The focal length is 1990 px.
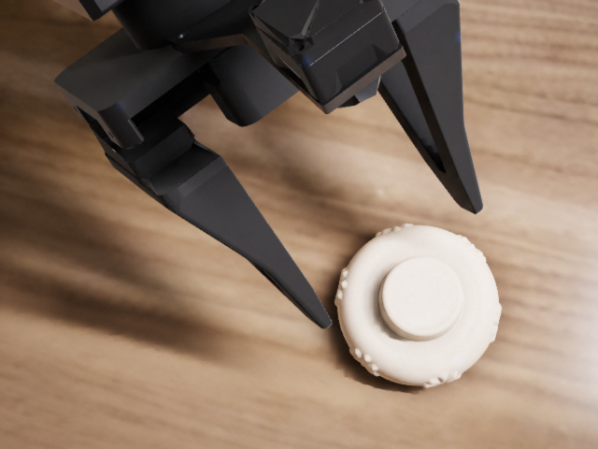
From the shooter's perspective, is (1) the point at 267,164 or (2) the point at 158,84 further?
(1) the point at 267,164

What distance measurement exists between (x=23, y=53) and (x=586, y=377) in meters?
0.214

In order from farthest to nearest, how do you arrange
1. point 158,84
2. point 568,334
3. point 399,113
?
point 568,334, point 399,113, point 158,84

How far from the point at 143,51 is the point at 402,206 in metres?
0.132

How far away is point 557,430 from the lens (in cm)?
64.0

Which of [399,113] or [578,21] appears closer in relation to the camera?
[399,113]

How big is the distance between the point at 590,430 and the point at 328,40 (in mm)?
222

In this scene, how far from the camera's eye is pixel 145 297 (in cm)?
64.7

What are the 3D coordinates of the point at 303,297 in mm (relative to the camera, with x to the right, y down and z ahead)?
(1, 21, 580)

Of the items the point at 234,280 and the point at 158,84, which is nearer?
the point at 158,84

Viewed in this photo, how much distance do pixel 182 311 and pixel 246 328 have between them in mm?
21

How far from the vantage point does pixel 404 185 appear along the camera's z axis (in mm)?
656

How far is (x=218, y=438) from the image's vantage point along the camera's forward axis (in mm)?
638

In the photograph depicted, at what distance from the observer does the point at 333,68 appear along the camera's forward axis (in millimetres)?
474

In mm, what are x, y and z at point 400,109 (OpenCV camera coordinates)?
(31, -35, 603)

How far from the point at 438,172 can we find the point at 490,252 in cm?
5.6

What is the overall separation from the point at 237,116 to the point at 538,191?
0.150 m

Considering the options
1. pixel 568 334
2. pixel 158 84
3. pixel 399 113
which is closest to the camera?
pixel 158 84

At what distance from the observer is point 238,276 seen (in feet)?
2.129

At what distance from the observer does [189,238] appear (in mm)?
651

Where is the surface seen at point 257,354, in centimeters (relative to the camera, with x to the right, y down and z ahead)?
(-1.3, 4.2, 64.4)

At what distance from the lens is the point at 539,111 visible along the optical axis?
2.173ft

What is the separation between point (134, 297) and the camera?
647mm
